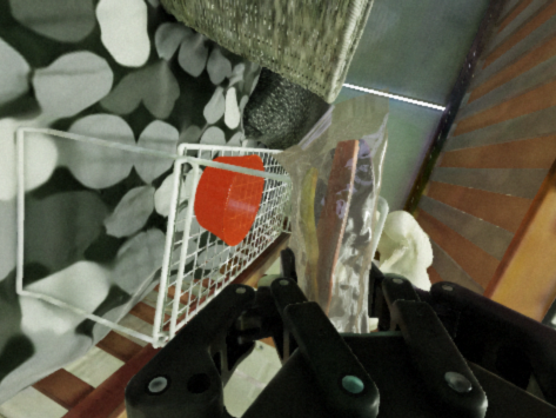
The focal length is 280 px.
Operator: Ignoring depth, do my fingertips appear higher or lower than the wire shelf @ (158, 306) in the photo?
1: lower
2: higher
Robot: 2: higher
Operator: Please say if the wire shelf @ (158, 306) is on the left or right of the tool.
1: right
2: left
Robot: 2: left
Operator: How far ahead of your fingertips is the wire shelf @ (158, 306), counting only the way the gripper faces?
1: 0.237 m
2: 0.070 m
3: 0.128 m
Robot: 3: 0.128 m
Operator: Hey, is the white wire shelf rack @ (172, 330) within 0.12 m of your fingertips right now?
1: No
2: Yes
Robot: 1: No
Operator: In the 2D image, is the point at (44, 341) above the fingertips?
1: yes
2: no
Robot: 2: no
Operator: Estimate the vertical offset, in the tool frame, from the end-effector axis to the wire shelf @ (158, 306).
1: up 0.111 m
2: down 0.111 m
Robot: 2: down 0.111 m
